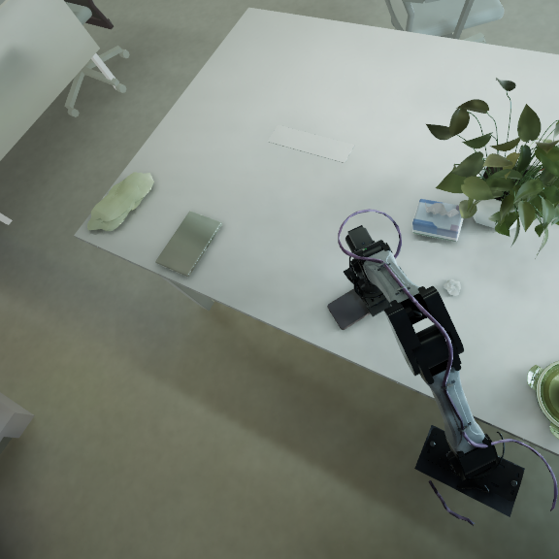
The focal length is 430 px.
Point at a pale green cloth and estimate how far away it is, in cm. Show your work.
Position in the image: (112, 206)
Opposite edges: (93, 229), (147, 172)
Size in the image = √((147 - 93)² + (229 - 172)²) = 79 px
Real size ≈ 25.8 cm
Distance = focal length × real size / size in the image = 430 × 25.8 / 79 = 140.4 cm
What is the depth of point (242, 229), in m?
1.304
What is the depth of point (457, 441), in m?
0.771
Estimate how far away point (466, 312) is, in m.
1.074
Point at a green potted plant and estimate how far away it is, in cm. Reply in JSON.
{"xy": [496, 195], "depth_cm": 99.6}
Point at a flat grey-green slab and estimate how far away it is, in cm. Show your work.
Position in the image: (182, 246)
Opposite edges: (171, 269), (206, 216)
Size in the image = √((206 - 171)² + (269 - 216)²) = 64 px
Real size ≈ 19.7 cm
Distance = focal length × real size / size in the image = 430 × 19.7 / 64 = 132.4 cm
